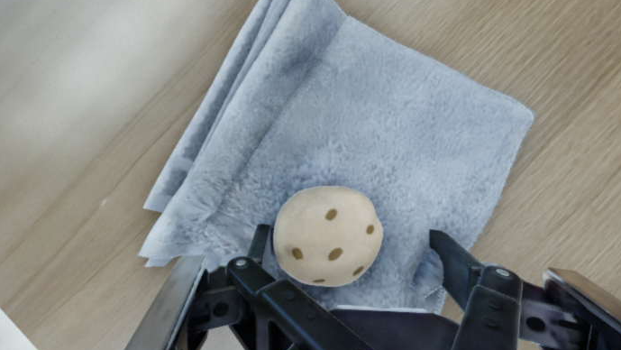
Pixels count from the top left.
Would the beige cookie make it through a 7 cm-wide passage? (yes/no)
Yes
